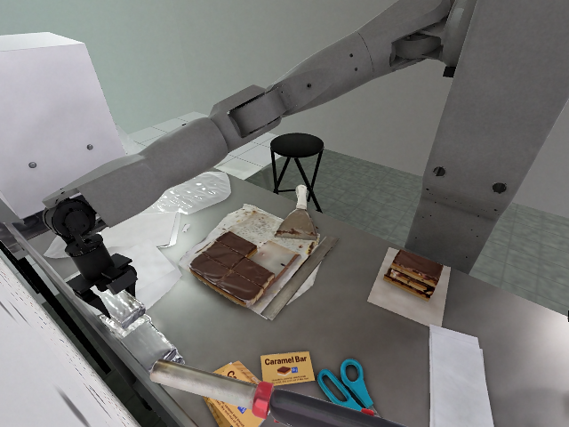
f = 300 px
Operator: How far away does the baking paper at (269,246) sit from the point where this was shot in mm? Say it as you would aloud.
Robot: Eight hundred thirty-eight millimetres.
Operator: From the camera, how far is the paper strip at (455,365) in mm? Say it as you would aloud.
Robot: Five hundred sixty-eight millimetres.
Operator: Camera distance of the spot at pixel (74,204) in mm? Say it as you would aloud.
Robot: Five hundred eleven millimetres.
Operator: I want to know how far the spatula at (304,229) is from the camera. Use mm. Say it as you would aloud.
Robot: Eight hundred eighty-eight millimetres.
